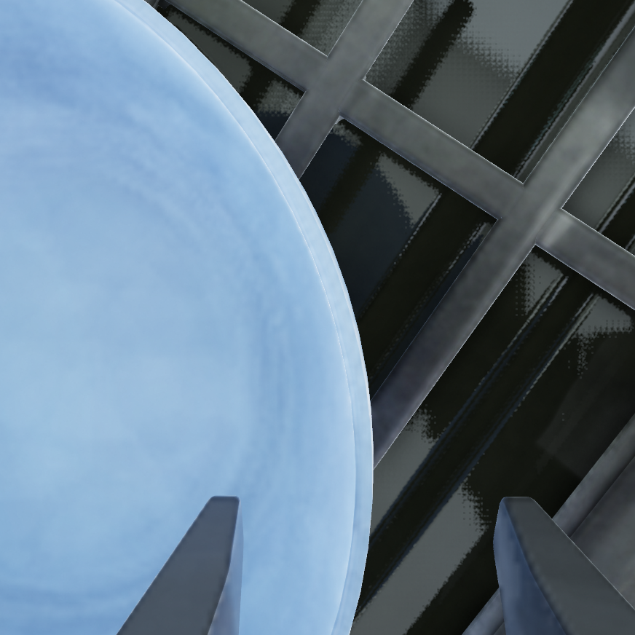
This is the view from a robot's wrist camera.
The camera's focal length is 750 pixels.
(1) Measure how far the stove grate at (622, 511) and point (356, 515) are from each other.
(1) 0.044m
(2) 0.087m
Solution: 2
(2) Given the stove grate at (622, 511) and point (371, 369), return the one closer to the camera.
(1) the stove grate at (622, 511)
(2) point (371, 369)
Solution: 1
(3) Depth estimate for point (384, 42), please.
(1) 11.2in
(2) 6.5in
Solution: 2
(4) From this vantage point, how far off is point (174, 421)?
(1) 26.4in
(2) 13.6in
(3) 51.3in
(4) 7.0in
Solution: 4
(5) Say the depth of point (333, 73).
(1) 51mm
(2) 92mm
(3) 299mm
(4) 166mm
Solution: 4
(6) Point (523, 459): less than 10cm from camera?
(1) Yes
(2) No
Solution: 2
